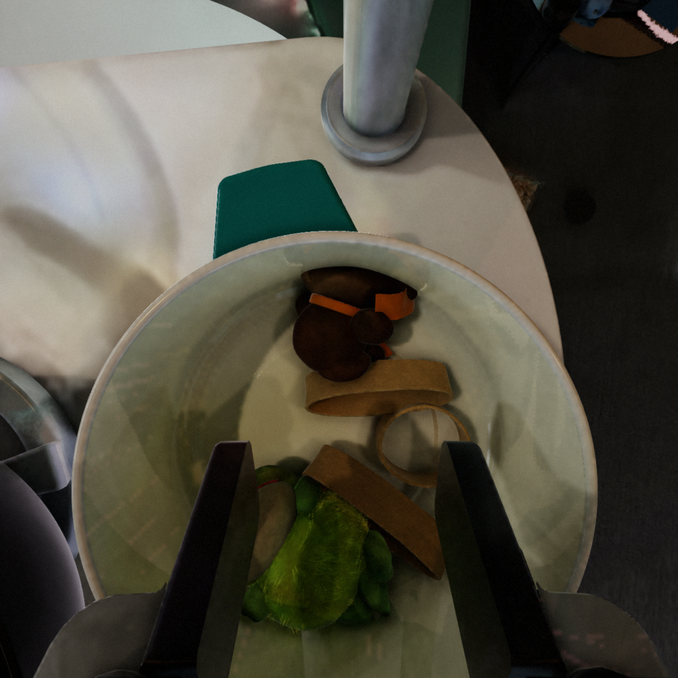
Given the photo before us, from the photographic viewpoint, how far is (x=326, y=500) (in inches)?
5.88

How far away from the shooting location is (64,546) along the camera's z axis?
143mm

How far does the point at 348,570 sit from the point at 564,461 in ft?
0.243

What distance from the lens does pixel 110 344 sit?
0.632 feet

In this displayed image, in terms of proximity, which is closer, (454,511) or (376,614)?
(454,511)

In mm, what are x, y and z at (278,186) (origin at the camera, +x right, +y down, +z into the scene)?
(-14, -37, 109)

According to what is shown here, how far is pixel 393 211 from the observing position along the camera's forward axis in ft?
0.623

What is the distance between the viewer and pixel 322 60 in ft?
0.617

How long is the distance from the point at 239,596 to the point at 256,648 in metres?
0.074

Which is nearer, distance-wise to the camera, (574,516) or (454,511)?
(454,511)

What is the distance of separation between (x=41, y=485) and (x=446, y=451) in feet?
0.525

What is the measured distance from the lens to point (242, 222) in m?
0.109

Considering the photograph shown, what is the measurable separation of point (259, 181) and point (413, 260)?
0.042 m

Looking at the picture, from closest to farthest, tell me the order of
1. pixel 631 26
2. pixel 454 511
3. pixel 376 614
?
pixel 454 511 → pixel 376 614 → pixel 631 26

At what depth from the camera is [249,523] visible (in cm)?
8.2

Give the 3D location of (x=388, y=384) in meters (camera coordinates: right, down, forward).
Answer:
(0.016, 0.015, 0.146)

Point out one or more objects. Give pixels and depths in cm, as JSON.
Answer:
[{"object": "tan band", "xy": [330, 400], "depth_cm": 15.8}, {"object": "brown plush toy", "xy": [329, 337], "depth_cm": 14.0}]

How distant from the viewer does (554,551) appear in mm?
115
